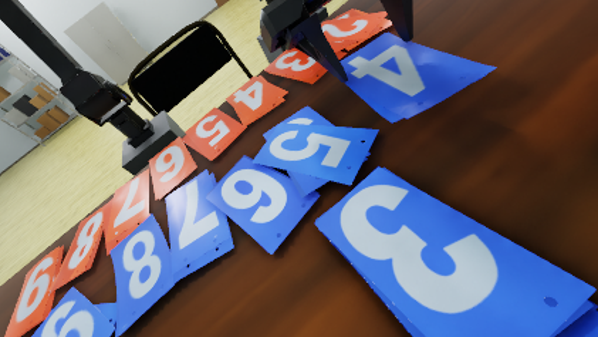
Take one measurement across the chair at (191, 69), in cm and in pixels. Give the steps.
Physical size ≈ 43.5 cm
Endpoints: (140, 104), (229, 44)
Size in pixels = √((229 − 140)² + (104 − 44)²) = 107 px
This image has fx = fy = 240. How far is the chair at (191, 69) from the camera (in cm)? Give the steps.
Depth = focal length × physical size / size in pixels = 240 × 43.5 / 107 = 97.6 cm
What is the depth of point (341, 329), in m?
0.17
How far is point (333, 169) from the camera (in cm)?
25.3
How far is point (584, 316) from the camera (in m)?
0.12
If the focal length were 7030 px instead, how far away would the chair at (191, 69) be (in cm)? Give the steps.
Depth = focal length × physical size / size in pixels = 7030 × 43.5 / 107 = 2858.0 cm
